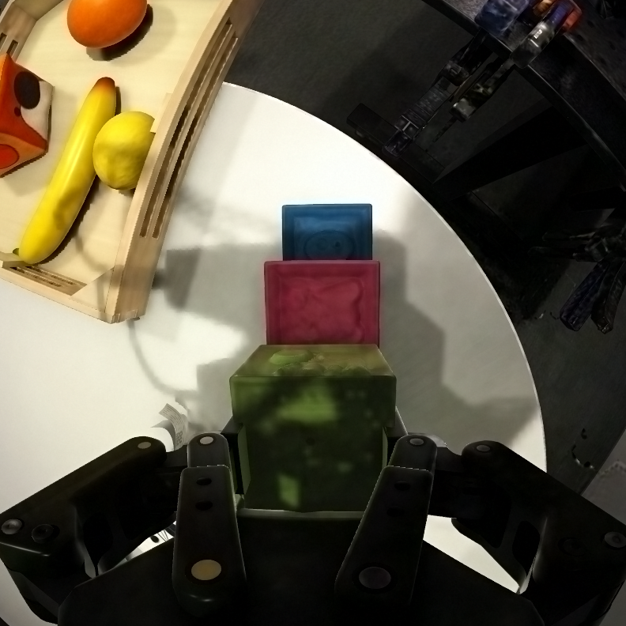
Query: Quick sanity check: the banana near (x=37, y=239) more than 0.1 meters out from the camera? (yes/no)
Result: Yes.
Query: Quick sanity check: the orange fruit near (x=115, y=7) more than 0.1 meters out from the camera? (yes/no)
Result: Yes.
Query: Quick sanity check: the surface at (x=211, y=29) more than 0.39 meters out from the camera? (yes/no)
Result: No.
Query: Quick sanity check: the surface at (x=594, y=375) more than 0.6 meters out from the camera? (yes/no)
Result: Yes.
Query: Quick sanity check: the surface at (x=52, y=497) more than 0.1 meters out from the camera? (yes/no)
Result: No.
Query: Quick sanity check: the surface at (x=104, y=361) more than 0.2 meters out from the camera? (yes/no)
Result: Yes.
